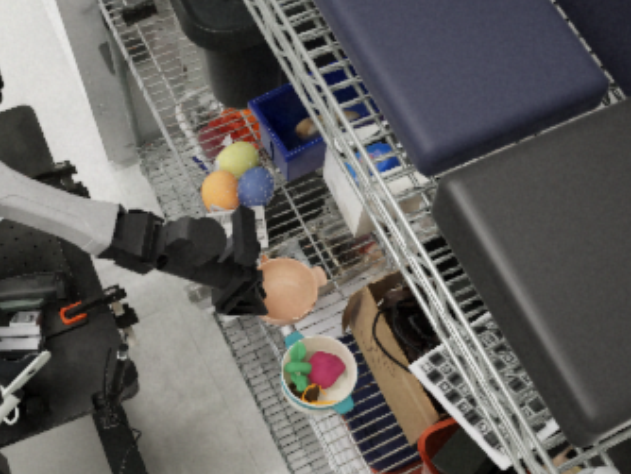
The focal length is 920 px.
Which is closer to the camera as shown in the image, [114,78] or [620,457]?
[620,457]

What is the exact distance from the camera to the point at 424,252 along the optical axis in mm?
704

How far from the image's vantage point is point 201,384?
229.1cm

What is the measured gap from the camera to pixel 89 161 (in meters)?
2.570

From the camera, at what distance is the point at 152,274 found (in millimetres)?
2422

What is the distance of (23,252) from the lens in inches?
61.99

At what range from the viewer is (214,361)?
7.609ft

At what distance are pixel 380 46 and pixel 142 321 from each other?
1728 mm

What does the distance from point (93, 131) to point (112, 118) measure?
0.315 m

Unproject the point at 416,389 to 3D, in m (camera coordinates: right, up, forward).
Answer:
(0.150, -0.227, 1.346)

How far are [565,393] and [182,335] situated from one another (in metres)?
1.819

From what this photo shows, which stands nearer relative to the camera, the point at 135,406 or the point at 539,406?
the point at 539,406

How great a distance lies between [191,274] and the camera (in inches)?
52.43

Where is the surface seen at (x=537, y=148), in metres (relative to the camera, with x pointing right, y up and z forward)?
(0.167, 0.067, 0.685)

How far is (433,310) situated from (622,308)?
0.527 feet

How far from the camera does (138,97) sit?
7.543ft

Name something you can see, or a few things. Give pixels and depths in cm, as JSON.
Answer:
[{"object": "blue rectangular box", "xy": [441, 27], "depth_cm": 75.9}, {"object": "magenta toy", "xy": [320, 363], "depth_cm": 151.0}]

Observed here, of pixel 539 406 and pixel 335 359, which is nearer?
pixel 539 406
